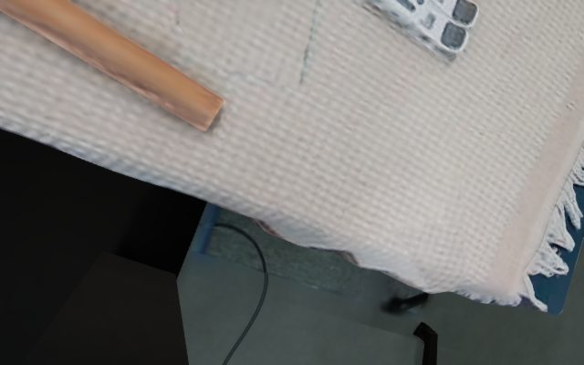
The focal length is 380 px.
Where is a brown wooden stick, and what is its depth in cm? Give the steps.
Pixel: (110, 48)
Edge pixels: (100, 70), (122, 34)
Span in the image = √((122 - 100)² + (70 - 34)²) = 42 px
Actual span ≈ 3.0 cm
Depth = focal length · actual span / span in the image = 380 · 3.0 / 42 = 27.1 cm
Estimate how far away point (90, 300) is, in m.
0.459
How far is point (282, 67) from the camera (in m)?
0.340
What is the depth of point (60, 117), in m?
0.284
